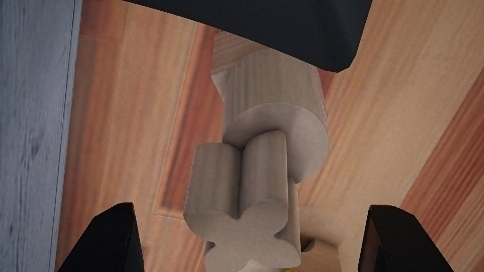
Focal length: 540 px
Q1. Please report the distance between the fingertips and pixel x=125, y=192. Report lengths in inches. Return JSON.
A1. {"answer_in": 6}

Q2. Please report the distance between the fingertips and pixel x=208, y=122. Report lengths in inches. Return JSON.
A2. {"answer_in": 5}

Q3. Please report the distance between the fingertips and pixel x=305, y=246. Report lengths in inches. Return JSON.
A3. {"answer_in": 7}

